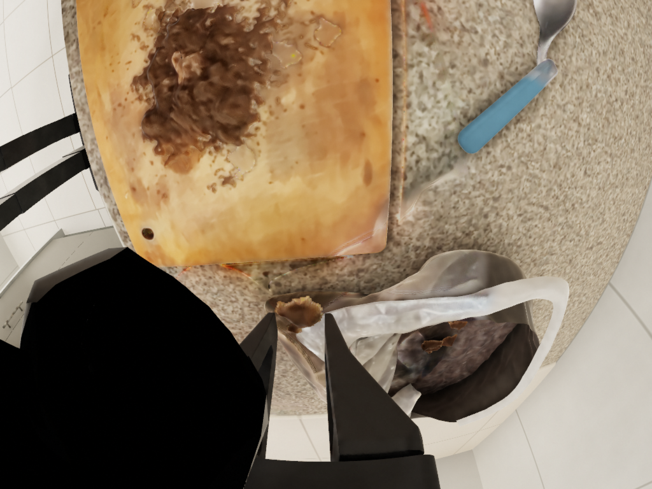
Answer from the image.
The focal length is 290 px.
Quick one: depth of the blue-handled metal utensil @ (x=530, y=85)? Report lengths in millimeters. 144 mm
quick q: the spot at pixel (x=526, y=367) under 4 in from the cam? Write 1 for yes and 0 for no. 0
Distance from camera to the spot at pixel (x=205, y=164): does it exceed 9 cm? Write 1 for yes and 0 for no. 1
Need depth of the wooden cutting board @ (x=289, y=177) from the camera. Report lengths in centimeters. 18.8 cm
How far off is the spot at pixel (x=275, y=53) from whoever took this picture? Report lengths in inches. 5.6 in
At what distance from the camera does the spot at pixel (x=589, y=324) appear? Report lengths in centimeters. 33.7 cm
